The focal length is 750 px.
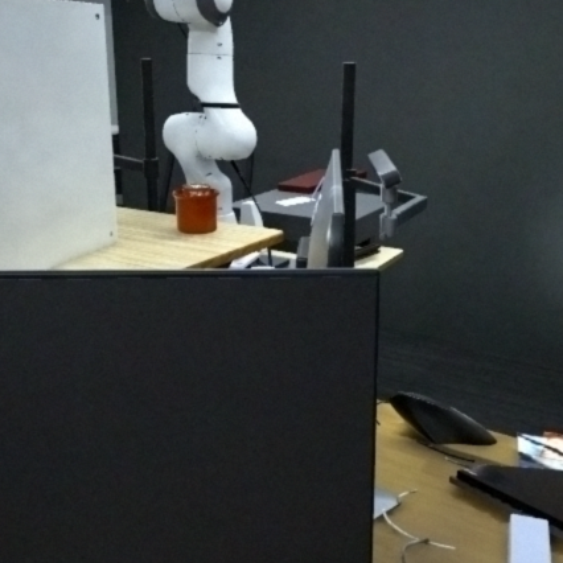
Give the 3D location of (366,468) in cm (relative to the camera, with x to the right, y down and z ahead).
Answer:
(8.4, 18.4, 73.2)

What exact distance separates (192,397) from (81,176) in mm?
664

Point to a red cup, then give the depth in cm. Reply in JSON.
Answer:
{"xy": [198, 216], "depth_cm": 142.6}

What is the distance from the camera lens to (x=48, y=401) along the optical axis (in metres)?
0.712

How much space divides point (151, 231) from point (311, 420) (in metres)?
0.829

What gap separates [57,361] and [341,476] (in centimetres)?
29.6

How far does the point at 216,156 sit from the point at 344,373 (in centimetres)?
120.2

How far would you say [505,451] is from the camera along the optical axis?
125.6 cm

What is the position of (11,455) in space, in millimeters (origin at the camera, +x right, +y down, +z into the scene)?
(-263, 169, 725)

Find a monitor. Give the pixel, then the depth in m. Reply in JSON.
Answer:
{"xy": [190, 403], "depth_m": 0.714}

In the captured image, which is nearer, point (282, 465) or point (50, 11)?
point (282, 465)

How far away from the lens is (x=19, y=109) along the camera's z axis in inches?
43.36

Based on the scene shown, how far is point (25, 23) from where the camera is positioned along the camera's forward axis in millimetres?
1094

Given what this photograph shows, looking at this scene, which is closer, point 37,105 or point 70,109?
point 37,105

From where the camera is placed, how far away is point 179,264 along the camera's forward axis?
1233 mm

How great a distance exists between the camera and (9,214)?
1.108 metres

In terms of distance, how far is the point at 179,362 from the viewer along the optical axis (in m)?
0.704

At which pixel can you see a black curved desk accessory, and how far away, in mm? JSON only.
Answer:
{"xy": [430, 410], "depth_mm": 1296}

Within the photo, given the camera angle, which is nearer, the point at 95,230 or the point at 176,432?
the point at 176,432

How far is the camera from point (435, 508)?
1.097m
